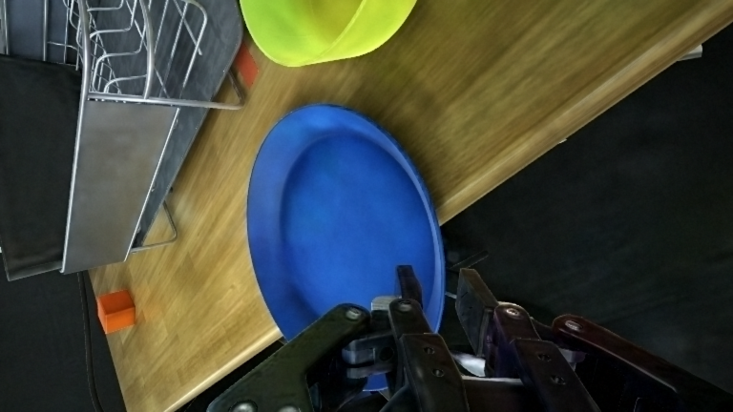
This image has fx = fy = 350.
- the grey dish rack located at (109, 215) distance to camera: 33.3 centimetres
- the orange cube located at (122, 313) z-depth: 65.4 centimetres
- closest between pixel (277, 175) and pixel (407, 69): pixel (407, 69)
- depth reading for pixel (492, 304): 13.4 centimetres
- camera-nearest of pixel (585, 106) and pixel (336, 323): pixel (336, 323)
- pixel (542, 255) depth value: 88.6 centimetres
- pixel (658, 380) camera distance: 9.5 centimetres
